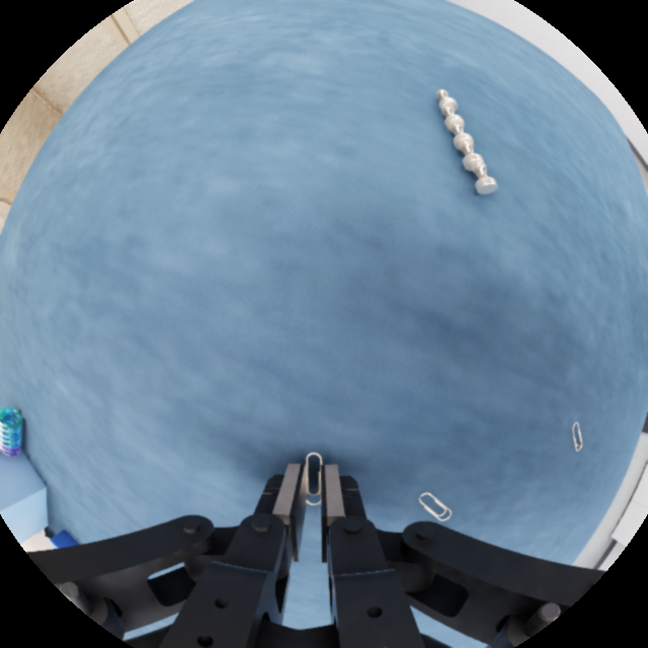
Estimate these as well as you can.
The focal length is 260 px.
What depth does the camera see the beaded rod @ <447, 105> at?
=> Estimated at 10.1 centimetres.
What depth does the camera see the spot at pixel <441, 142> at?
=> Estimated at 10.9 centimetres.
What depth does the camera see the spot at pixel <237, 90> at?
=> Estimated at 11.0 centimetres.
